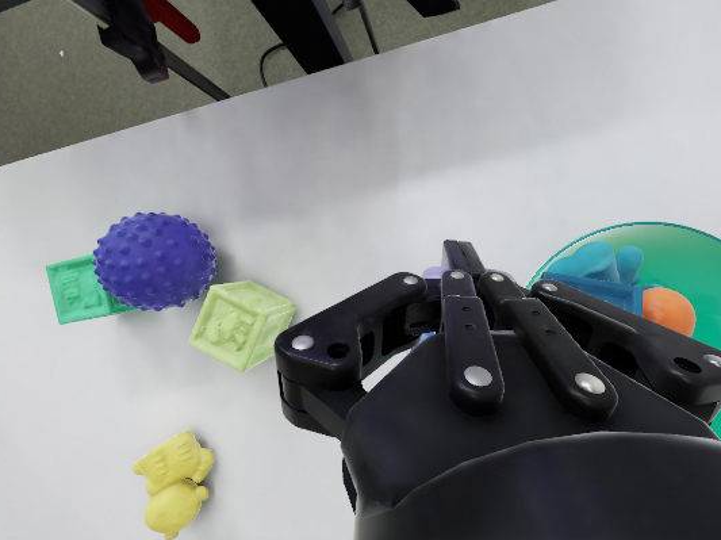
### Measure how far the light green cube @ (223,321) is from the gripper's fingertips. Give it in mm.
204 mm from the fingertips.

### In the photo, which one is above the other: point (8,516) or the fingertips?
The fingertips appear above point (8,516) in the photo.

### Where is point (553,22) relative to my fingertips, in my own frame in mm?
Looks like 99 mm right, 129 mm up and 180 mm forward.

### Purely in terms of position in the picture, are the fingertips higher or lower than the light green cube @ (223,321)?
In the picture, the fingertips appear higher than the light green cube @ (223,321).

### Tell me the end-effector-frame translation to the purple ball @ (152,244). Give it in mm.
The hand-frame displacement from the fingertips to the purple ball @ (152,244) is 216 mm left, 25 mm down and 78 mm forward.

